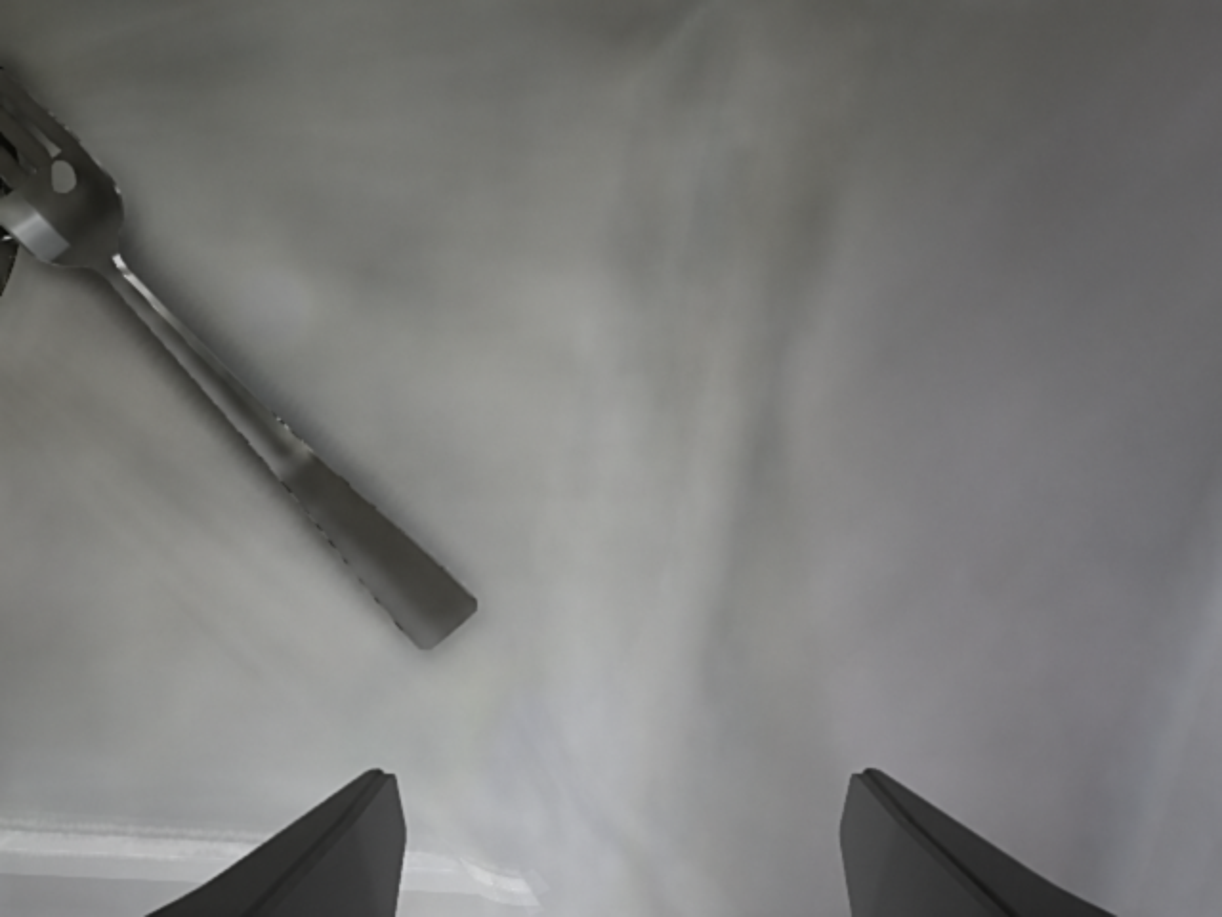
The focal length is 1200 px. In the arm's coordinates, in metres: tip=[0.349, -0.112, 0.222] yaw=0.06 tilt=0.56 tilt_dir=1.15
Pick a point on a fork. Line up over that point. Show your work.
Fork: at (69, 234)
Where the gripper would land: (389, 420)
Error right in the image ≈ -0.078 m
Error up in the image ≈ 0.052 m
Image right, in the arm's axes = (cos(yaw), sin(yaw)) = (cos(0.06), sin(0.06)) = (0.998, 0.060)
Image up, in the arm's axes = (-sin(yaw), cos(yaw)) = (-0.060, 0.998)
Move = error right * image right + error up * image up = -0.078 * (0.998, 0.060) + 0.052 * (-0.060, 0.998) = (-0.081, 0.047) m
New position = tip + move = (0.349, -0.112) + (-0.081, 0.047) = (0.268, -0.065) m
Length of the move = sqrt((-0.081)^2 + 0.047^2) = 0.094 m
Lined up to begin with (within 0.02 m)? 0.094 >= 0.02, so no
